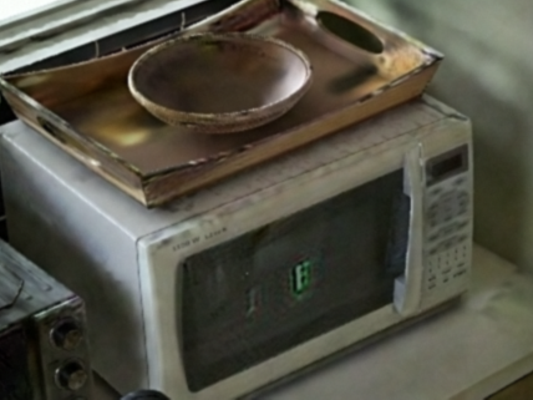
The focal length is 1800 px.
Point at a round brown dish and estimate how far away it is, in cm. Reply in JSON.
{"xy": [194, 72], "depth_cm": 251.5}
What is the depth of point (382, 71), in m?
2.538
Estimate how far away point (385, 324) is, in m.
2.505
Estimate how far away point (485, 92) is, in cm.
259.3
